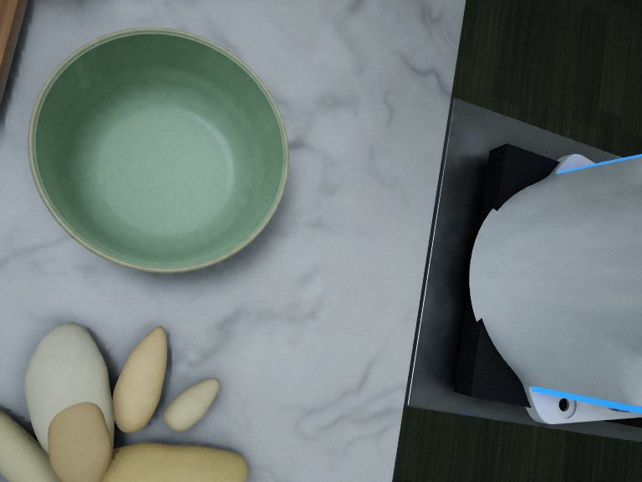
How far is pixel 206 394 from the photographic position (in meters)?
0.27

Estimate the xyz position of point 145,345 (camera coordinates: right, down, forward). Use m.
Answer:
(-0.089, 0.053, 0.266)

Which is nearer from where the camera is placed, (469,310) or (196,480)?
(196,480)

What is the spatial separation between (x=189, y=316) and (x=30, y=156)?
0.376 ft

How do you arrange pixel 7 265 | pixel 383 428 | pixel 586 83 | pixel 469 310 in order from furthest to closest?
1. pixel 586 83
2. pixel 469 310
3. pixel 383 428
4. pixel 7 265

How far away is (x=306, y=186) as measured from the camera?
31.9 centimetres

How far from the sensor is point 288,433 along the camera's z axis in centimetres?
30.0

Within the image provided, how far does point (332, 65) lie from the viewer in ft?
1.09

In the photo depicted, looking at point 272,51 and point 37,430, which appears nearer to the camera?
point 37,430

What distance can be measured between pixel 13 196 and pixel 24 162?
0.02 metres

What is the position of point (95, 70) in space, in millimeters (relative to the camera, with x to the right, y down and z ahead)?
(-108, -82, 251)

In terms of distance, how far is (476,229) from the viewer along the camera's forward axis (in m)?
0.37

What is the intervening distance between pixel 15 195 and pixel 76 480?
0.14 m

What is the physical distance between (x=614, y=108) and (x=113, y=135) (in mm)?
1732

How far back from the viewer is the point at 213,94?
0.29m

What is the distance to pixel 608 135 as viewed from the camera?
5.268 feet

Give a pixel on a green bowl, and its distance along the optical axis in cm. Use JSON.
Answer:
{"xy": [153, 106], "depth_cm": 28.7}

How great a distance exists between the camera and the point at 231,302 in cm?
29.7
